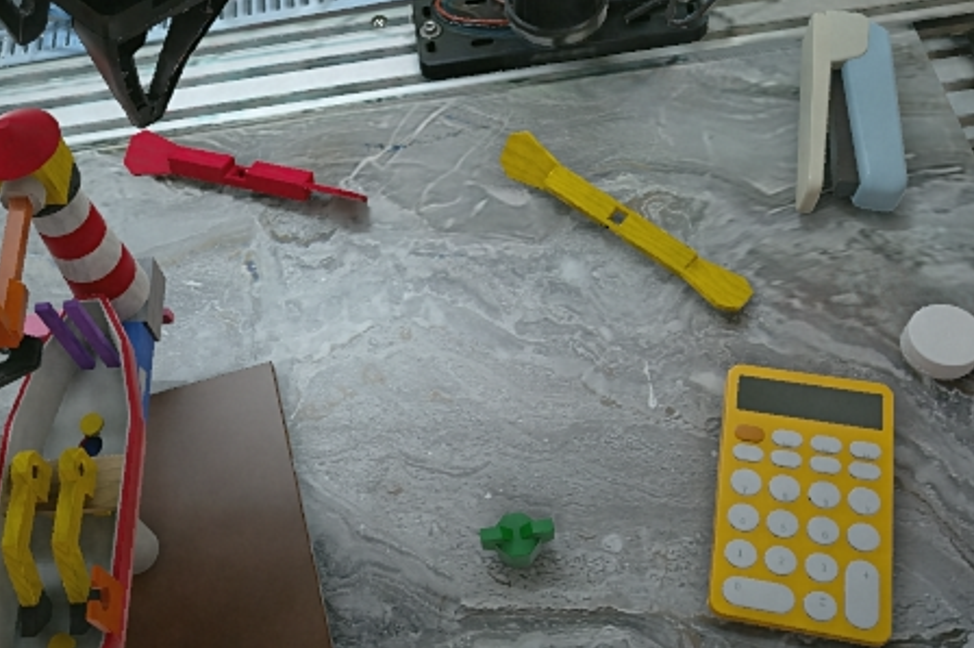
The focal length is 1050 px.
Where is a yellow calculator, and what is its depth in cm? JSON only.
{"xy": [833, 557], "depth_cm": 52.7}
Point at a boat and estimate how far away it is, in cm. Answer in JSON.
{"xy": [68, 566], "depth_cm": 45.8}
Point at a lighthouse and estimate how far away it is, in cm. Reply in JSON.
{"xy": [96, 264], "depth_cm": 53.0}
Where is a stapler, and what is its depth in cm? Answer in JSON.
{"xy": [853, 66], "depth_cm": 66.0}
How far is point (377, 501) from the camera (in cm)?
58.7
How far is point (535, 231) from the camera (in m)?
0.664
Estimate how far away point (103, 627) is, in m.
0.442
